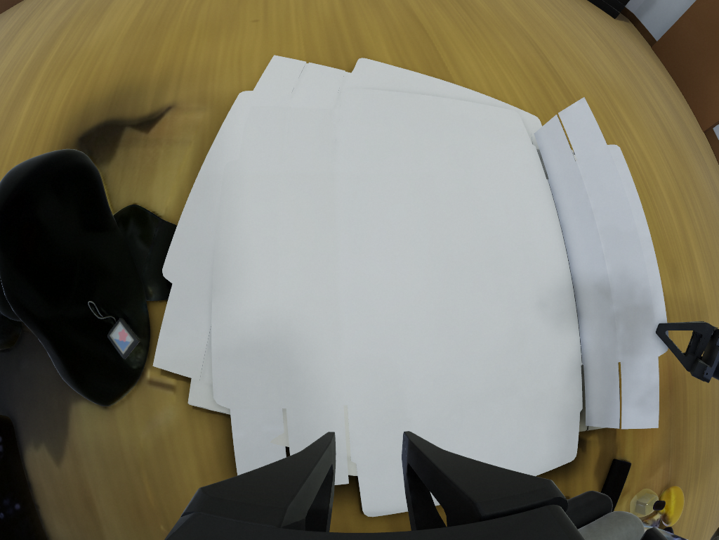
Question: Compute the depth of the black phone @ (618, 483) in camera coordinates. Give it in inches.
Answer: 15.0 in

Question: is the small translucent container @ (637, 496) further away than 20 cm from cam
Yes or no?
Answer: yes

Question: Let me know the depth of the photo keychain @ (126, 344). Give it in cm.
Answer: 31.2 cm

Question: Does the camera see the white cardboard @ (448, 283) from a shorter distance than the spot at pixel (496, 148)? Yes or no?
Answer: yes

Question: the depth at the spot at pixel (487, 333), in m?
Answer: 0.407 m

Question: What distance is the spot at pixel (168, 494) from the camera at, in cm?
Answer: 29.9 cm

